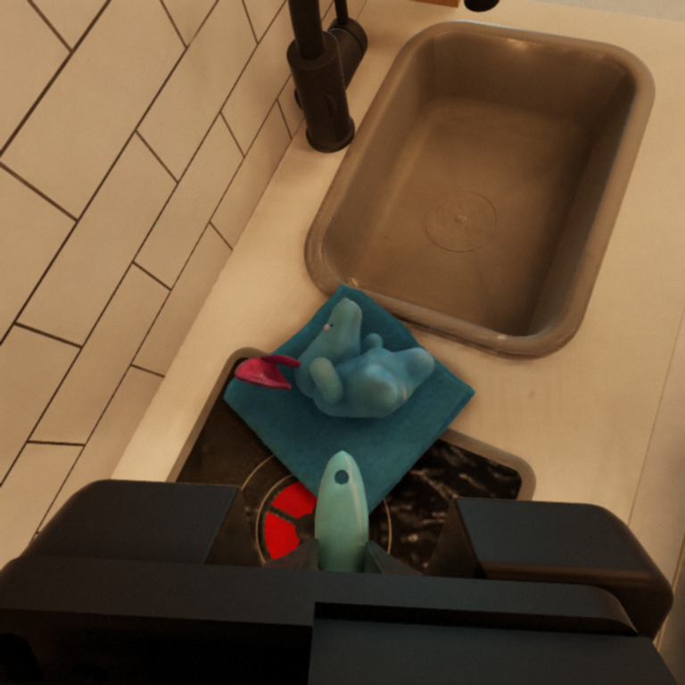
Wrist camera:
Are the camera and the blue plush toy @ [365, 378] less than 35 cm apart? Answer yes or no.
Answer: yes
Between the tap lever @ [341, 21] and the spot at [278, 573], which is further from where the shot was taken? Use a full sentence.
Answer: Comparing the spot at [278, 573] with the tap lever @ [341, 21], the object at greater depth is the tap lever @ [341, 21].
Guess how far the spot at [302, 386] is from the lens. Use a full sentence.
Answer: The range from the camera to the spot at [302, 386] is 21.9 cm.
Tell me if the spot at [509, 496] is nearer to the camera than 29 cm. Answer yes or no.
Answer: yes
